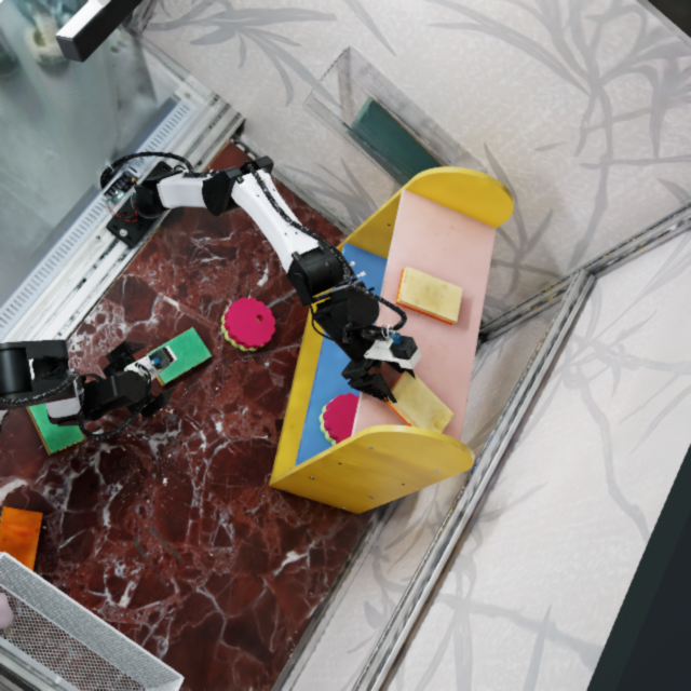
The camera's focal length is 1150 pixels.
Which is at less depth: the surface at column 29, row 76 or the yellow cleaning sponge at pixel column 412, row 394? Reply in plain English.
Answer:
Looks like the yellow cleaning sponge at pixel column 412, row 394.
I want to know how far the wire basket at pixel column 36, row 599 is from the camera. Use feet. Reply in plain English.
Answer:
5.9 feet or so.
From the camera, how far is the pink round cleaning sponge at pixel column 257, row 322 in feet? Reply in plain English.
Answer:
Close to 7.7 feet.
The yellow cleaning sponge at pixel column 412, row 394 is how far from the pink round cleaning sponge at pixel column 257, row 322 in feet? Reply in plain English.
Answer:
Estimated: 1.6 feet.
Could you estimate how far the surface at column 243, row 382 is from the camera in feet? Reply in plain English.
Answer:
Estimated at 7.6 feet.
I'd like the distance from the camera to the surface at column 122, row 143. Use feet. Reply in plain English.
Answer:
7.8 feet, roughly.
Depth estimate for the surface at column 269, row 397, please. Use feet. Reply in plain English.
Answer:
It's 7.7 feet away.
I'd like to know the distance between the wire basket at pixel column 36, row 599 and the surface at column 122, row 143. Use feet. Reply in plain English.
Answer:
About 3.3 feet apart.
